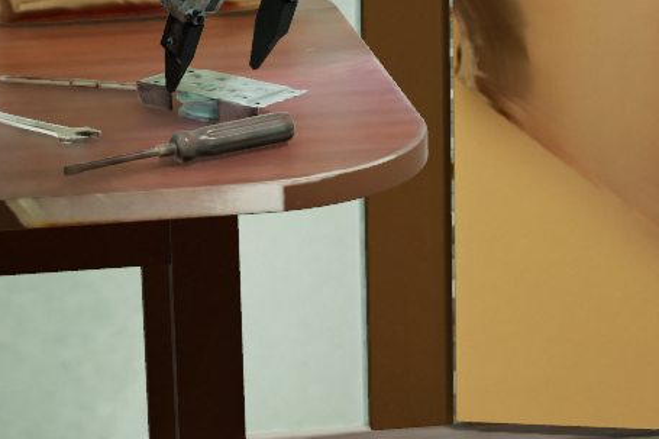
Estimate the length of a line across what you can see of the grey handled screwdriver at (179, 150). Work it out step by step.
Real span ≈ 2.0 cm
Edge pixels: (175, 132), (182, 163)
Span in pixels = √((182 - 175)² + (163 - 132)²) = 32 px
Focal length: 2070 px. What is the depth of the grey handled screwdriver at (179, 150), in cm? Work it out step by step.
Depth = focal length · real span / span in pixels = 2070 · 2.0 / 32 = 129.4 cm
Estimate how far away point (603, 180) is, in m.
1.918
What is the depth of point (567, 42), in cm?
189.3
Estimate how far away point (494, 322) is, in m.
1.969
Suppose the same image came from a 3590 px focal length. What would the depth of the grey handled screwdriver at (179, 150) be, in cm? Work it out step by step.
Depth = focal length · real span / span in pixels = 3590 · 2.0 / 32 = 224.4 cm
